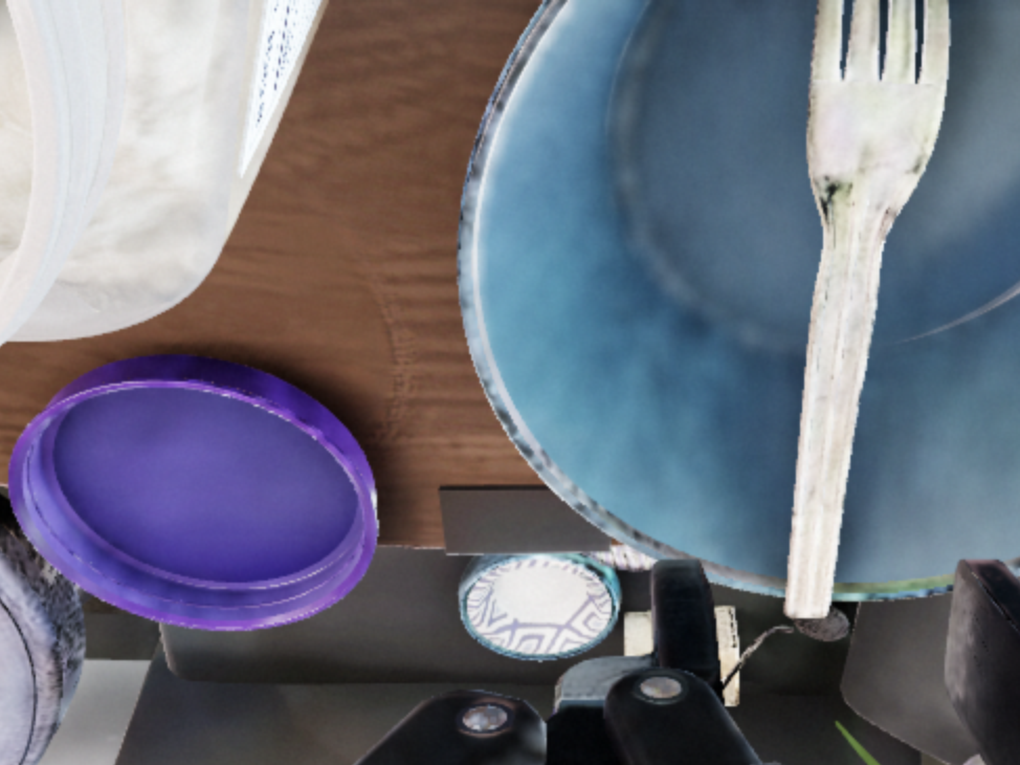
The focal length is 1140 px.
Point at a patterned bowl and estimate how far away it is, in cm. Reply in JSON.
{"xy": [558, 600], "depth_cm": 137.0}
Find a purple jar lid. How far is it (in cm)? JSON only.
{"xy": [229, 510], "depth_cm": 32.3}
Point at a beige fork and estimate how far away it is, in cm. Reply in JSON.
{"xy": [853, 135], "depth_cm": 22.0}
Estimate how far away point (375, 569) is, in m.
1.327
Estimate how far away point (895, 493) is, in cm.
27.6
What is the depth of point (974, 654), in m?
0.154
